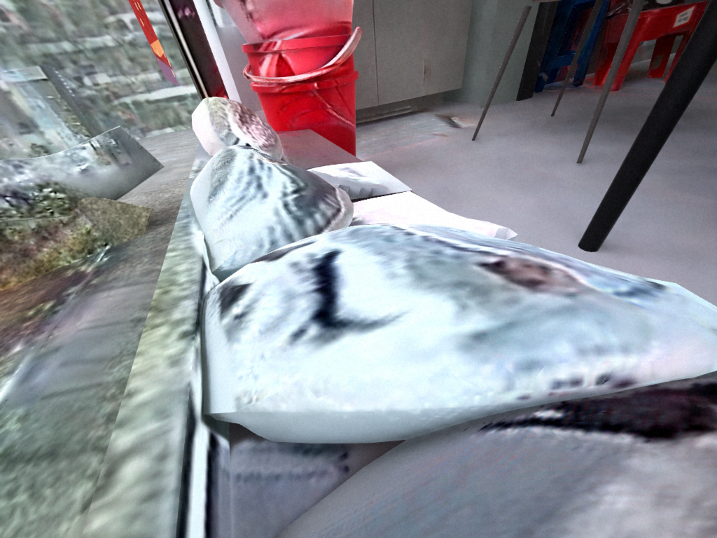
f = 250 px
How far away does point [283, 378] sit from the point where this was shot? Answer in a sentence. It's roughly 9.2 cm from the lens.
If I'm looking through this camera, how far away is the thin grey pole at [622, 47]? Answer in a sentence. It's about 62.8 cm away.
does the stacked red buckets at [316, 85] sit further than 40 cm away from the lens yes
